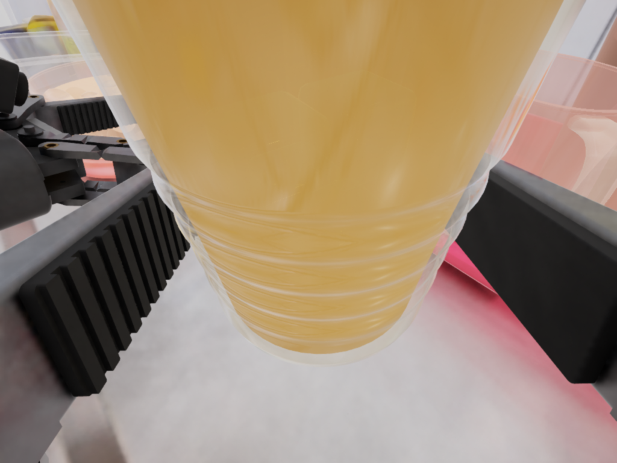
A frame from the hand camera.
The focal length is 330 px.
In this photo, of point (469, 219) and point (236, 372), the one closer to the camera is point (469, 219).
Point (508, 239) sits 0.063 m from the camera.
In this photo, of point (505, 173) and point (296, 437), the more distant one is point (296, 437).
The camera sees point (87, 429) at a depth of 0.162 m.
The range from the camera to point (561, 431) is 0.177 m.
